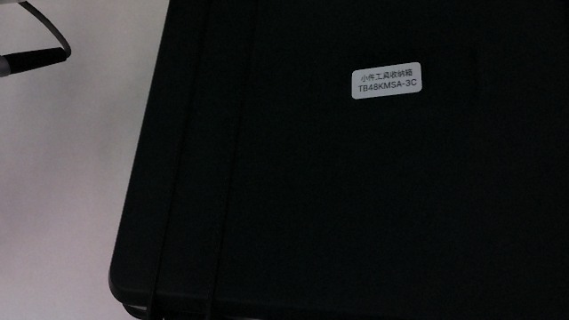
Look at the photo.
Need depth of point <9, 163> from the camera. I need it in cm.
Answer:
approx. 45.2 cm
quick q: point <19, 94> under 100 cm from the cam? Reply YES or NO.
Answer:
YES
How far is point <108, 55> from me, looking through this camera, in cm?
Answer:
approx. 45.6 cm
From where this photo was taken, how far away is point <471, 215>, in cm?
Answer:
approx. 16.2 cm
